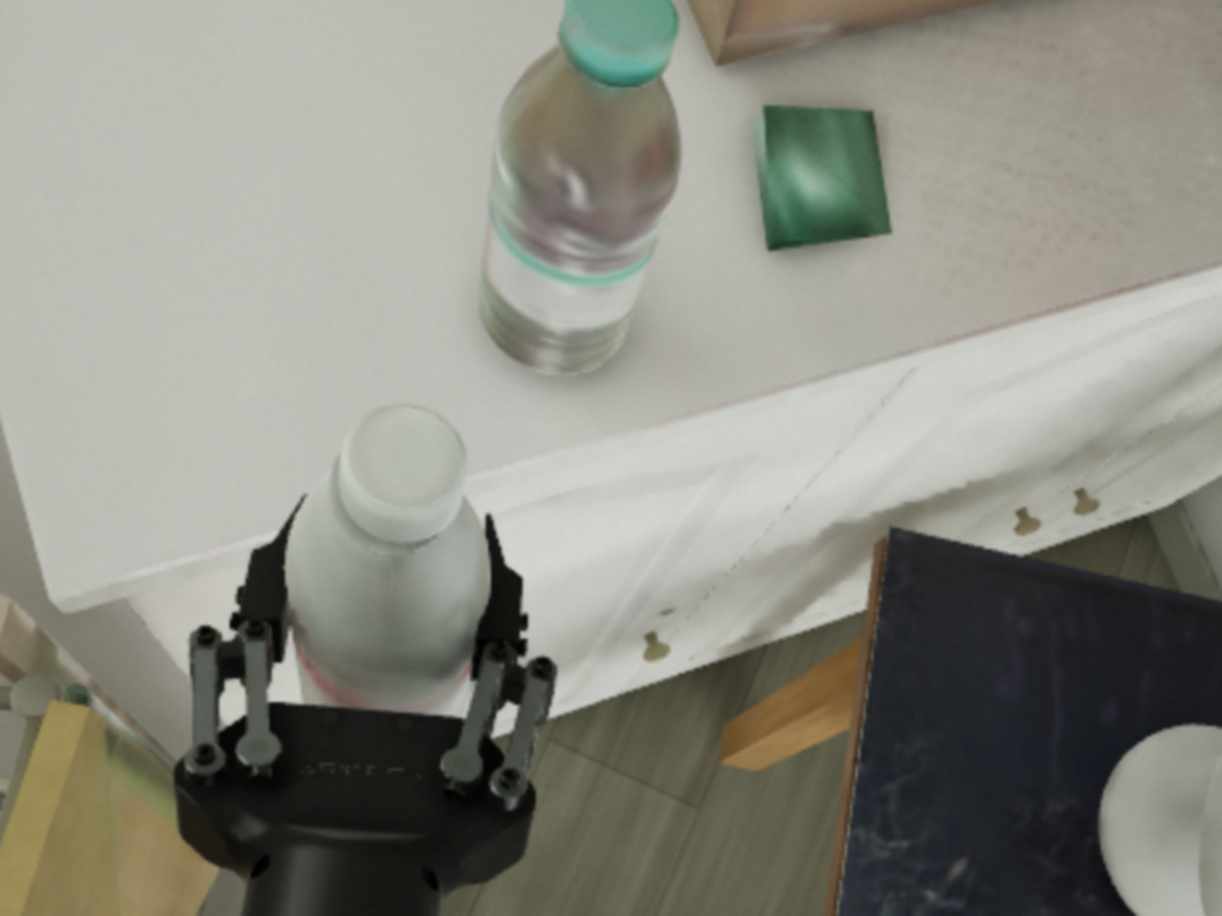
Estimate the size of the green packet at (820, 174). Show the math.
True size: about 6.3 cm
Edges: (812, 108), (829, 242)
Size in the image = sqrt((829 - 812)^2 + (242 - 108)^2) = 135 px
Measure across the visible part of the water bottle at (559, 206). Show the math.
True size: about 6.3 cm
Edges: (491, 182), (656, 240)
Size in the image = sqrt((656 - 491)^2 + (240 - 182)^2) = 175 px
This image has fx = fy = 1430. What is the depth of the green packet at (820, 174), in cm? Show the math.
Depth = focal length * true size / size in the image = 1430 * 6.3 / 135 = 66.7 cm
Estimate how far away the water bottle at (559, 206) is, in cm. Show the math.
Depth = focal length * true size / size in the image = 1430 * 6.3 / 175 = 51.5 cm
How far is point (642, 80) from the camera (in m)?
0.439
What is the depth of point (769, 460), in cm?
79.7
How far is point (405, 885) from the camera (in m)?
0.346
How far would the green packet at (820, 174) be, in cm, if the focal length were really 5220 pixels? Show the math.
Depth = focal length * true size / size in the image = 5220 * 6.3 / 135 = 243.6 cm
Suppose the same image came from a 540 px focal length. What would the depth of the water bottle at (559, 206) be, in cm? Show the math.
Depth = focal length * true size / size in the image = 540 * 6.3 / 175 = 19.4 cm
